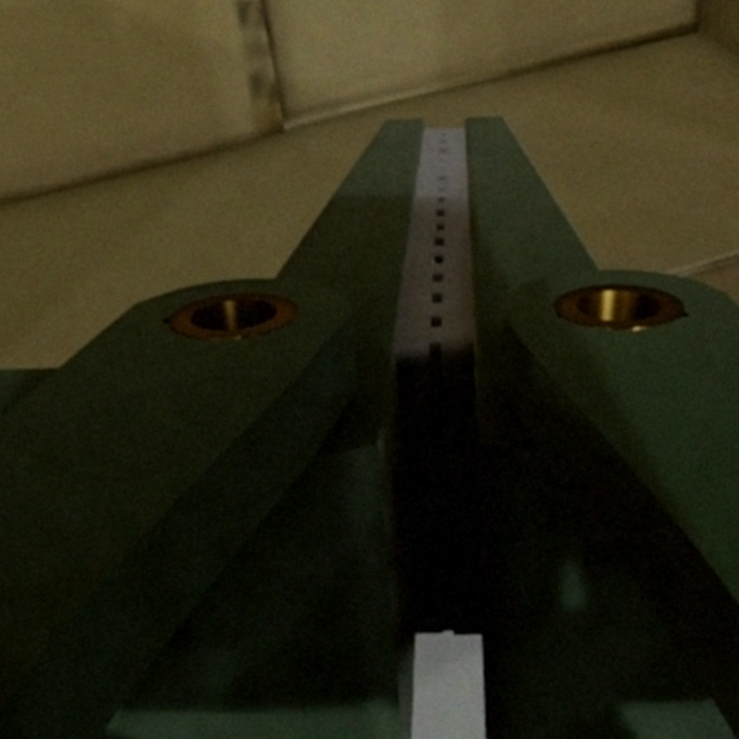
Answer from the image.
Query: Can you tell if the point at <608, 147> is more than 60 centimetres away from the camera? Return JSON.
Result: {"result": false}
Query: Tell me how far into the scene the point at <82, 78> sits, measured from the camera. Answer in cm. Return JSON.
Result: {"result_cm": 35.2}
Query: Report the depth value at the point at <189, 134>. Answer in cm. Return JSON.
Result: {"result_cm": 37.2}
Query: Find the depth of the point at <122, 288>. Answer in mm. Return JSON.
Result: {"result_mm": 317}
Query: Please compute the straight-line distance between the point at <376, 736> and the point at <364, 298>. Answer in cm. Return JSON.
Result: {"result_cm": 2.7}
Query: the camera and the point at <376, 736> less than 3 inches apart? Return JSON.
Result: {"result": true}
